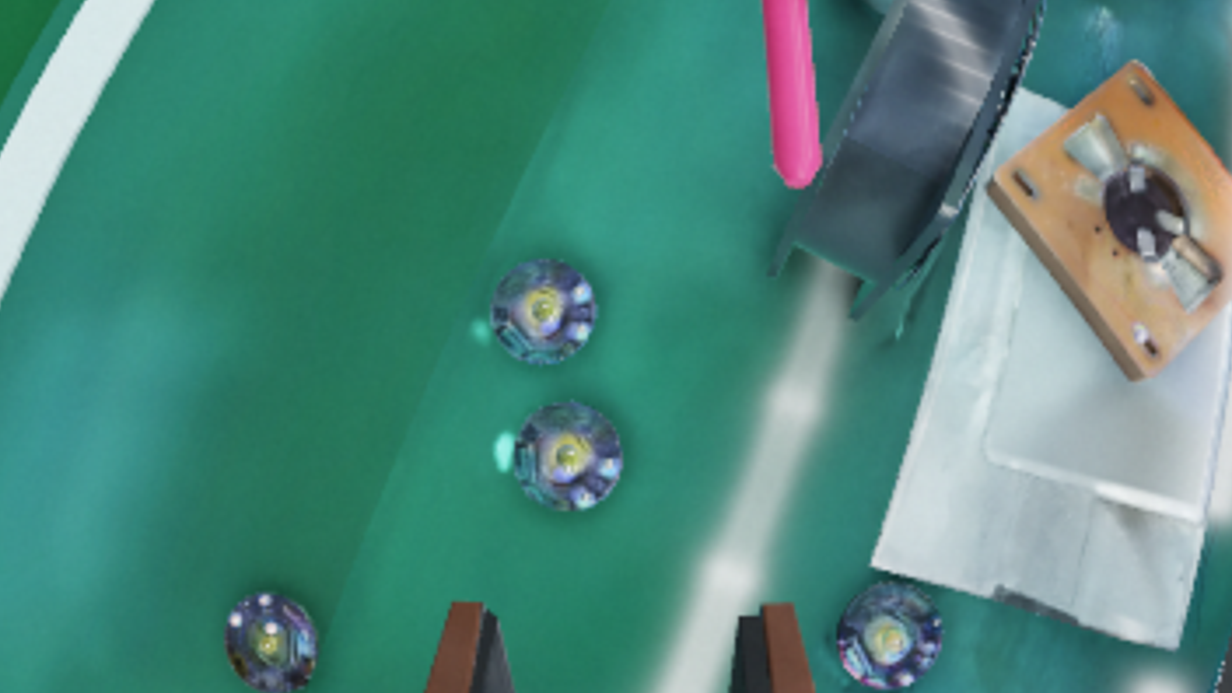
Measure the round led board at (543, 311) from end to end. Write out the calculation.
Real span ≈ 4.0 cm
Edge pixels: (490, 311), (595, 311)
Span in the image = 595 − 490 = 105 px
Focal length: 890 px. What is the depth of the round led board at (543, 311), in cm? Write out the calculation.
Distance = focal length × real span ÷ span in the image = 890 × 4.0 ÷ 105 = 33.9 cm
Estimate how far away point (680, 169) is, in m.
0.353
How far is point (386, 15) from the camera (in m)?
0.374
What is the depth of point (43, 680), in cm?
30.2
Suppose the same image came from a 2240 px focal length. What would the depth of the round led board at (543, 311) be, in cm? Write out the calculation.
Distance = focal length × real span ÷ span in the image = 2240 × 4.0 ÷ 105 = 85.3 cm
